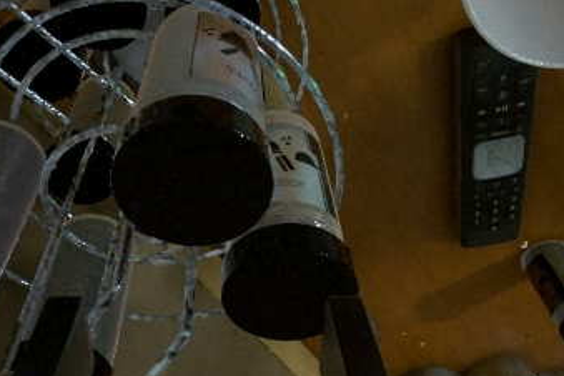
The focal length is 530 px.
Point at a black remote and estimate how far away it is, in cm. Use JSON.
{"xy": [499, 94], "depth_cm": 35.3}
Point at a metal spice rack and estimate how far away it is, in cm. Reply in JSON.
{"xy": [125, 59], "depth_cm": 36.1}
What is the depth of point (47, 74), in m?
0.264
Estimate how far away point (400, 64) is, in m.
0.371
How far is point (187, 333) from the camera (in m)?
0.153
